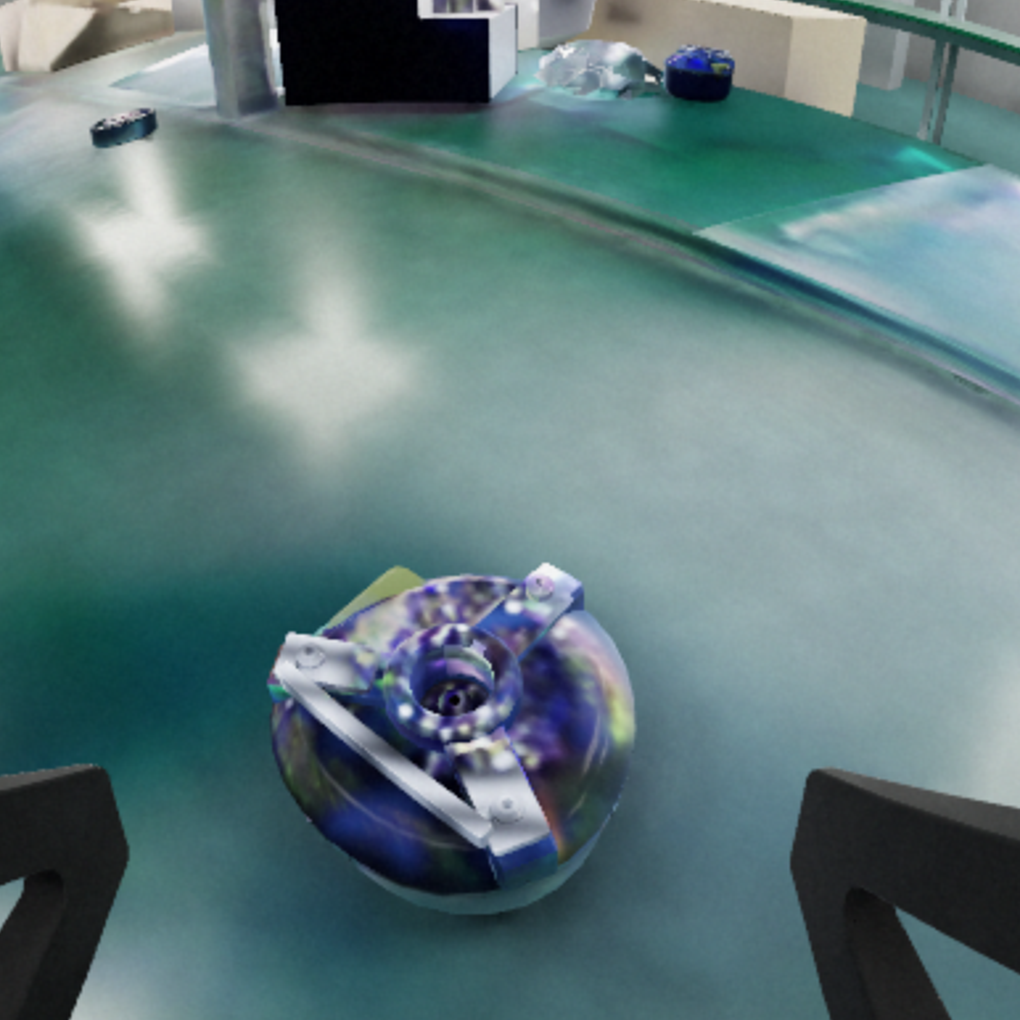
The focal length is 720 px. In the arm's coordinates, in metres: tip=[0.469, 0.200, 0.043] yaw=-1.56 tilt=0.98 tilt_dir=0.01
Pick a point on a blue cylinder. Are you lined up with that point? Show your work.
Blue cylinder: pixel (410, 704)
Where the gripper would land if lowered vertically: (473, 945)
Gap right in the image ≈ -0.009 m
Gap up in the image ≈ 0.031 m
Image right, in the arm's axes = (cos(yaw), sin(yaw)) = (cos(-1.56), sin(-1.56)) = (0.011, -1.000)
Image up, in the arm's axes = (-sin(yaw), cos(yaw)) = (1.000, 0.011)
Move = gap right × image right + gap up × image up = -0.009 × (0.011, -1.000) + 0.031 × (1.000, 0.011) = (0.031, 0.009) m
New position = tip + move = (0.469, 0.200) + (0.031, 0.009) = (0.500, 0.209) m
Length of the move = √(0.031² + 0.009²) = 0.032 m
Lined up (within 0.02 m)? 0.032 ≥ 0.02, so no
